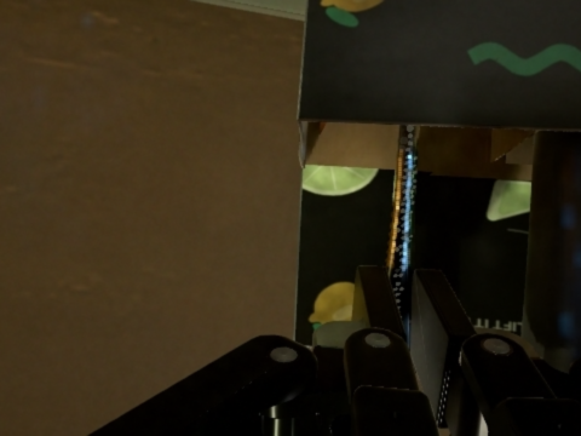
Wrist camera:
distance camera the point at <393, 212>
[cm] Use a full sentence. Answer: Seen from the camera, the point at <393, 212> lies at a depth of 16.8 centimeters.
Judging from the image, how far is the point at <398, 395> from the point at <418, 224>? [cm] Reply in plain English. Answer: Straight-line distance, the point at <398, 395> to the point at <418, 224>: 10.3 centimeters.
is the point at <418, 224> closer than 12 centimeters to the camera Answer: no
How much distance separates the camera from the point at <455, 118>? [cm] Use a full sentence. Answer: In camera coordinates, the point at <455, 118> has a depth of 14.4 centimeters.
